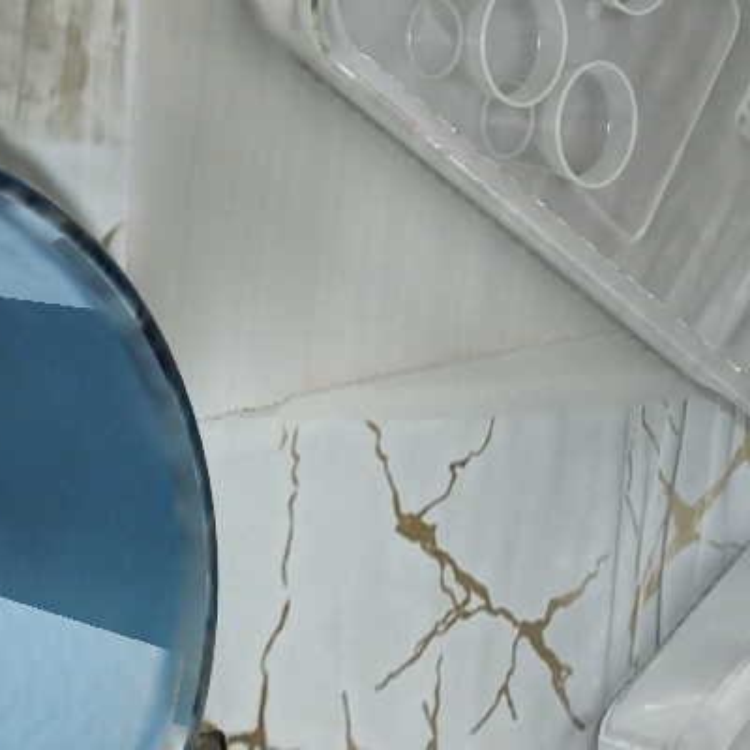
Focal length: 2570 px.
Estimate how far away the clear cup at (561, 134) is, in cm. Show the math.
Actual span ≈ 5.5 cm
Edges: (495, 156), (637, 111)
Apparent span = √((637 − 495)² + (156 − 111)²) = 149 px
Depth = focal length × actual span / apparent span = 2570 × 5.5 / 149 = 94.9 cm
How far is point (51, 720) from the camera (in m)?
0.71
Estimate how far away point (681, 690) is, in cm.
105.6
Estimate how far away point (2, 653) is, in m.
0.73
